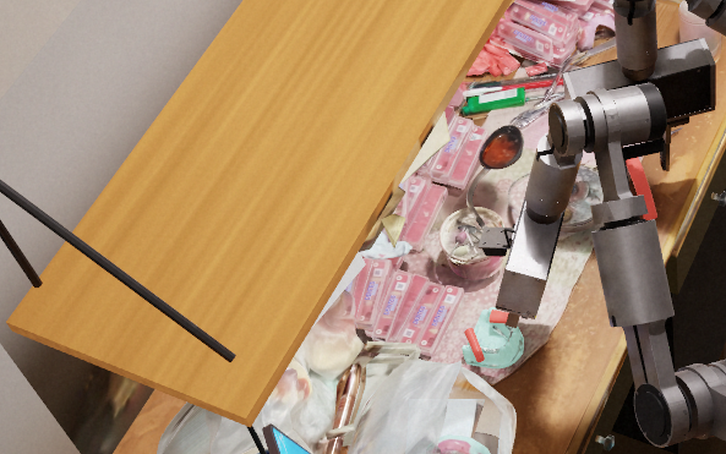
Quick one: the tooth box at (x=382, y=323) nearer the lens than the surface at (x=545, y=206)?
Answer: no
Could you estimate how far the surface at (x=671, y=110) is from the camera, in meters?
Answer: around 1.62 metres
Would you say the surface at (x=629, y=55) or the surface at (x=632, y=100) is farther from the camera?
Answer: the surface at (x=629, y=55)
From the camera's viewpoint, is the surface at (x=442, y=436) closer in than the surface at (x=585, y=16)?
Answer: yes
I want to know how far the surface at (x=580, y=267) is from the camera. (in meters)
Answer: around 1.71 metres
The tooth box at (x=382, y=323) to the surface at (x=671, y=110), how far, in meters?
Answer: around 0.41 metres
